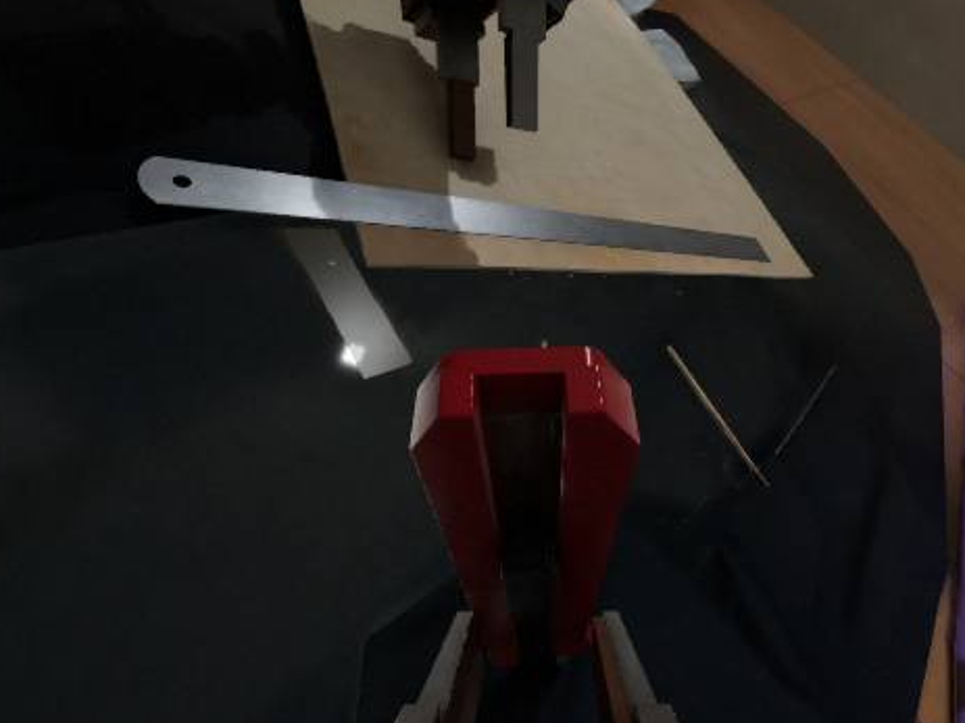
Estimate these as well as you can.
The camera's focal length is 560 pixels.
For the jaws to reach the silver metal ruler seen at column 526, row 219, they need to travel 0.8 cm left, 16.0 cm up and 19.4 cm forward.
